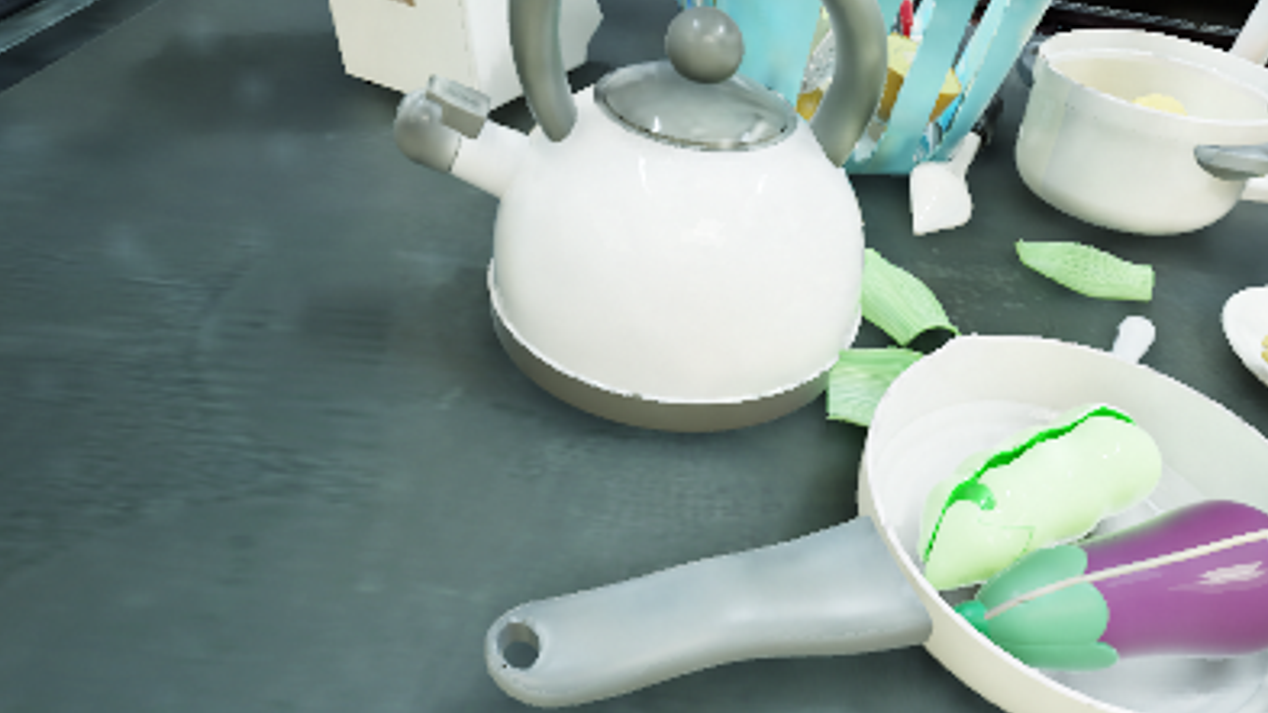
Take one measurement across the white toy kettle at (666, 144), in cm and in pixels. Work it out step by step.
Real size ≈ 12.1 cm
Opposite edges: (397, 114), (842, 164)
Size in the image = sqrt((842 - 397)^2 + (164 - 114)^2) = 448 px
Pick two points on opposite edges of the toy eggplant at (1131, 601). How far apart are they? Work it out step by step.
Real size ≈ 2.9 cm
Opposite edges: (1125, 529), (1137, 660)
Size in the image = sqrt((1137 - 1125)^2 + (660 - 529)^2) = 132 px
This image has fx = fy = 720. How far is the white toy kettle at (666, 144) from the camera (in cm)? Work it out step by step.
Depth = focal length * real size / size in the image = 720 * 12.1 / 448 = 19.4 cm
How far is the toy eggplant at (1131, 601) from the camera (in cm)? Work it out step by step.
Depth = focal length * real size / size in the image = 720 * 2.9 / 132 = 15.8 cm
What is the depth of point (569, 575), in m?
0.177
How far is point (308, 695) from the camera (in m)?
0.149
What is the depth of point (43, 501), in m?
0.170
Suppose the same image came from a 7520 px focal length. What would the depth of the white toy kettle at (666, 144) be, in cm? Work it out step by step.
Depth = focal length * real size / size in the image = 7520 * 12.1 / 448 = 203.1 cm
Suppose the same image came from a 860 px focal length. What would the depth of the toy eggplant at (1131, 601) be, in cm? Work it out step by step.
Depth = focal length * real size / size in the image = 860 * 2.9 / 132 = 18.9 cm
